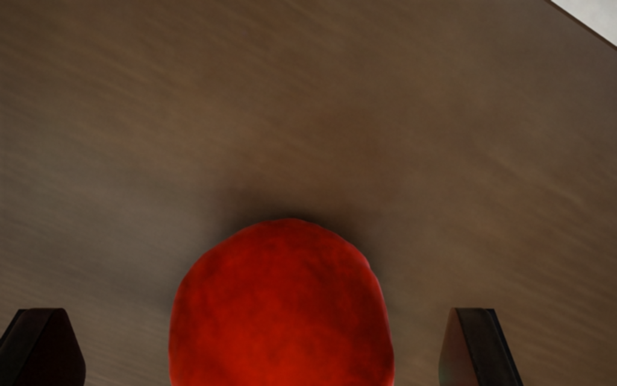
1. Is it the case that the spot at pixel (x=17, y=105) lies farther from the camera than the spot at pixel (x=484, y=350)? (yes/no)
Yes.
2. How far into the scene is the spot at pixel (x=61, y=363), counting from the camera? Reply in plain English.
The spot at pixel (x=61, y=363) lies at roughly 94 millimeters from the camera.
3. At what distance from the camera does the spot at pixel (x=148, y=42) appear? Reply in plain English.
Seen from the camera, the spot at pixel (x=148, y=42) lies at a depth of 104 millimeters.
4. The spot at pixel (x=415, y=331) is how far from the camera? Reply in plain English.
The spot at pixel (x=415, y=331) has a depth from the camera of 150 millimeters.
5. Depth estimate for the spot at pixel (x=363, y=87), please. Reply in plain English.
The spot at pixel (x=363, y=87) is at a depth of 108 millimeters.
